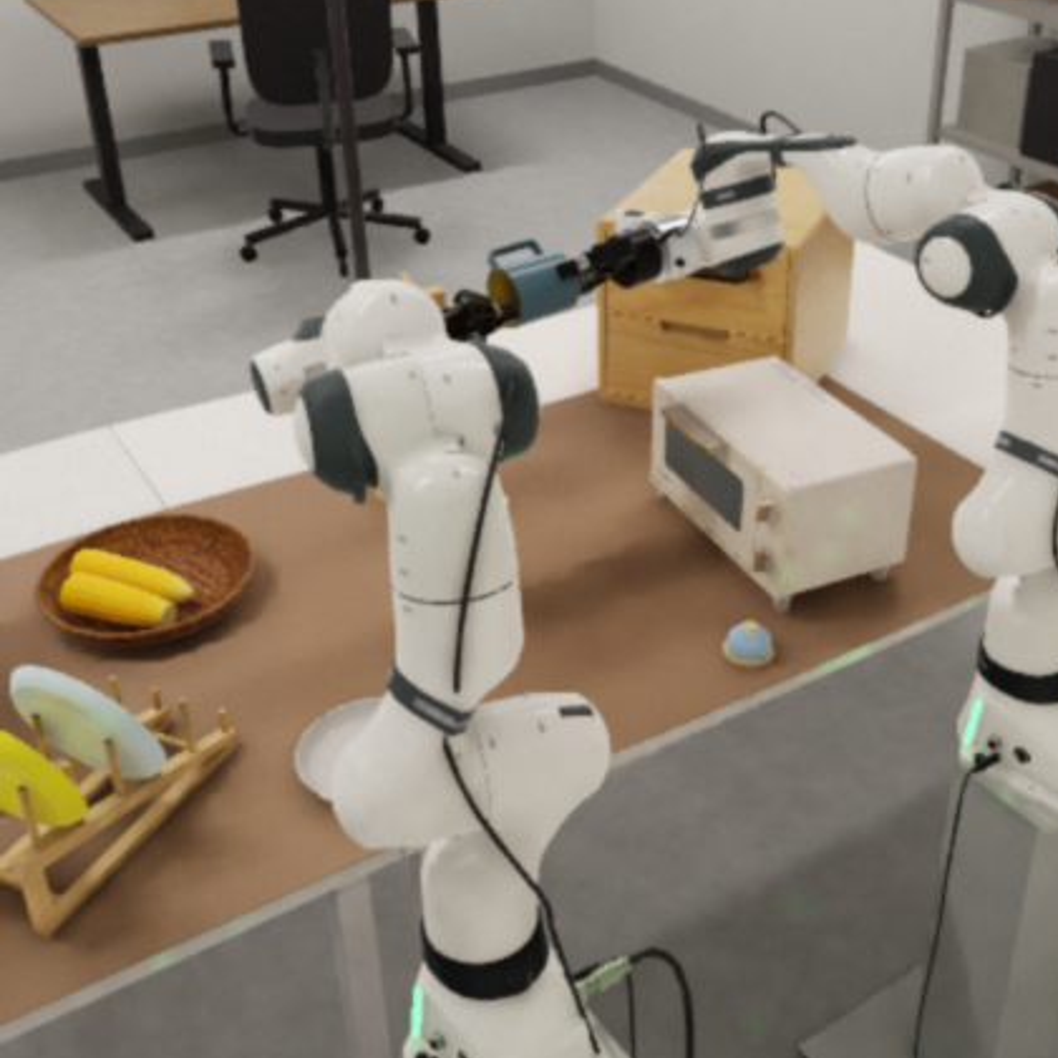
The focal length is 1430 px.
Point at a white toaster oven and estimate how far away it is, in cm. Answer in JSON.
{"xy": [819, 459], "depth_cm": 190.0}
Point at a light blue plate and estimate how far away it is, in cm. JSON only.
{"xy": [76, 719], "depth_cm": 147.4}
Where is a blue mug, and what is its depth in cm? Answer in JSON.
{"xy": [540, 301], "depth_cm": 181.4}
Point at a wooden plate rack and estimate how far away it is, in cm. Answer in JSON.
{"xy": [44, 852], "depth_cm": 140.6}
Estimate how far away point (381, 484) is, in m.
1.23
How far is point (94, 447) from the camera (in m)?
2.29
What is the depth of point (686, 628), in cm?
190.2
